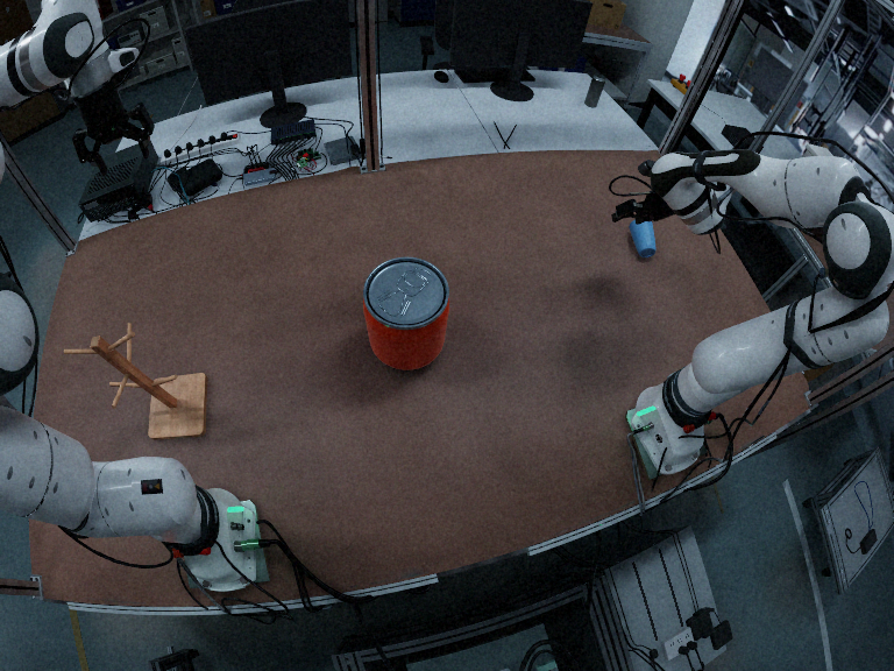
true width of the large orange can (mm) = 163
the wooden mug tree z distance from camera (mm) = 844
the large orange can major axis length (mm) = 242
